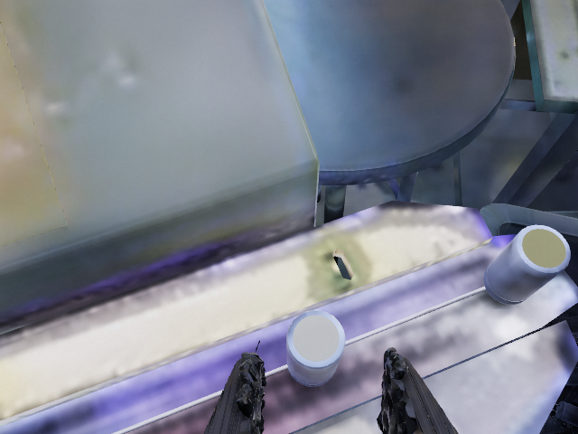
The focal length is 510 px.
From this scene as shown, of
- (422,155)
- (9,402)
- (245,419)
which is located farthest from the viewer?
(422,155)

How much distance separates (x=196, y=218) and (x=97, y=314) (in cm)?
3.7

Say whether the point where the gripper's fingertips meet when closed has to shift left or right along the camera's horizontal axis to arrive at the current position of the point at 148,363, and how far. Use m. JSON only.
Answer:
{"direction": "left", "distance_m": 0.043}

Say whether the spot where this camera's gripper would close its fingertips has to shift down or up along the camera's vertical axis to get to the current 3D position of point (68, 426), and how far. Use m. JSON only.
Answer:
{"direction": "down", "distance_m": 0.020}

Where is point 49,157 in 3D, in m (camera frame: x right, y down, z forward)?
(-0.064, -0.016, 0.137)

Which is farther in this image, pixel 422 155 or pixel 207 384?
pixel 422 155

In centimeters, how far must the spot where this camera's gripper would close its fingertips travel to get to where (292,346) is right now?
0.8

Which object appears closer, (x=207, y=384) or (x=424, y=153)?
(x=207, y=384)

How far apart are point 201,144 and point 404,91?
35.1 centimetres

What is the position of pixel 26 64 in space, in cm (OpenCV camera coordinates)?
(-7.1, -4.1, 13.9)

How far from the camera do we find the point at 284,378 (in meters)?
0.137

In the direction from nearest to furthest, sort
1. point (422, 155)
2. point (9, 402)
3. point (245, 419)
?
point (245, 419) → point (9, 402) → point (422, 155)

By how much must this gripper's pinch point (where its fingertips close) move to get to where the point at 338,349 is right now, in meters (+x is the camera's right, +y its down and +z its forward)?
(0.004, -0.004, 0.003)

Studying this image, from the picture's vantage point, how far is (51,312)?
0.164 meters

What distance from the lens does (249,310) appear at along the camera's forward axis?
14.0 cm

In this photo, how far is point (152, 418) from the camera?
0.436 feet

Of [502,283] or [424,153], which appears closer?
[502,283]

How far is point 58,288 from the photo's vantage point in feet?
0.501

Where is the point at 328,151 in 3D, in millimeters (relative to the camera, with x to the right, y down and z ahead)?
(33, -54, 428)

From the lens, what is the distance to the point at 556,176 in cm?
109.6

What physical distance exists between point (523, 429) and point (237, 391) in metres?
0.076

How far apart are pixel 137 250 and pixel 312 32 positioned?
0.402m

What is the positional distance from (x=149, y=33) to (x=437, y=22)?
0.421 m

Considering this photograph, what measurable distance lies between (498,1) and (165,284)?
1.625 feet

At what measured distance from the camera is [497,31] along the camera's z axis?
48.8cm

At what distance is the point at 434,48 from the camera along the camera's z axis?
1.579 ft

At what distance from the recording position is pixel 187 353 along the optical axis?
0.449 feet
